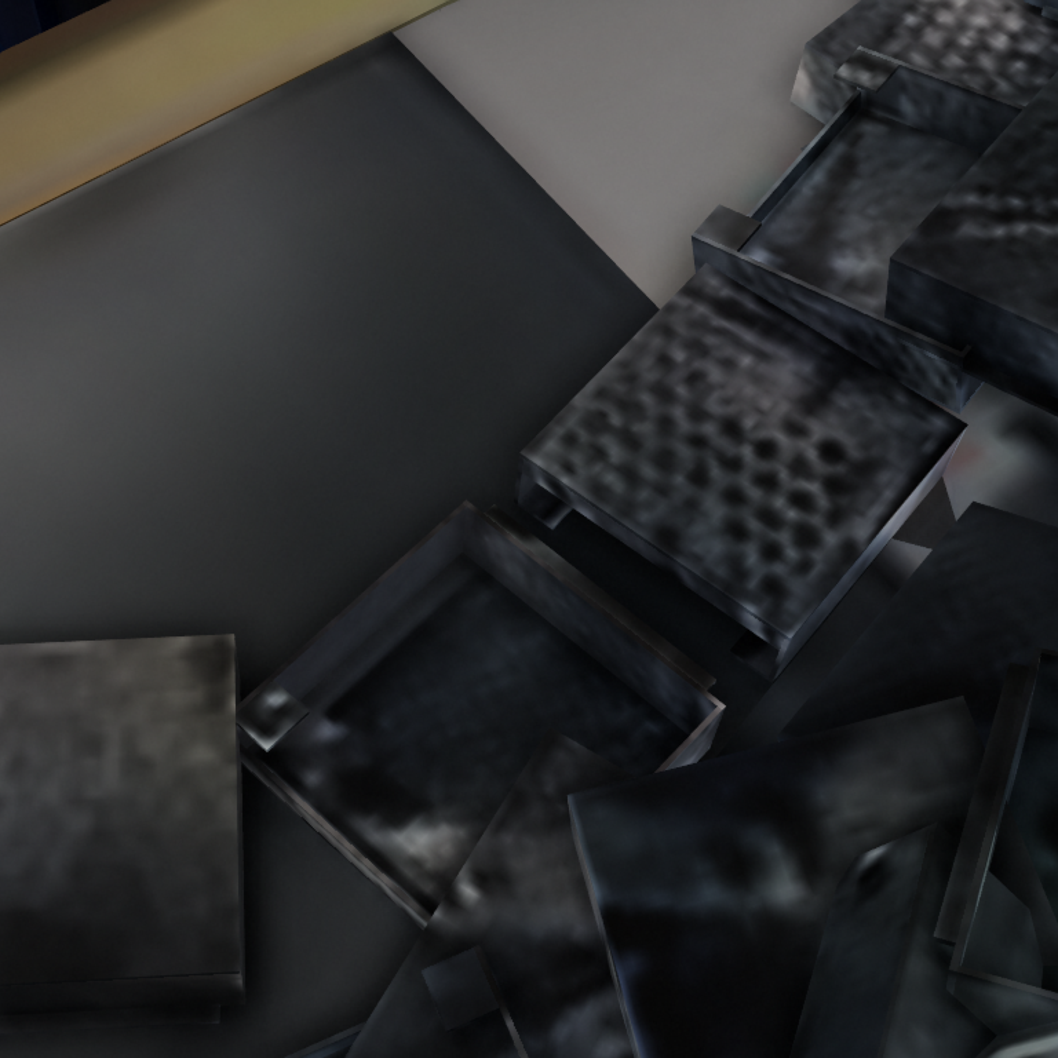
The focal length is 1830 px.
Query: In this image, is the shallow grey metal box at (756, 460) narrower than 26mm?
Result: no
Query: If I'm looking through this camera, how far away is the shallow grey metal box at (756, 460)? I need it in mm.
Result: 237mm
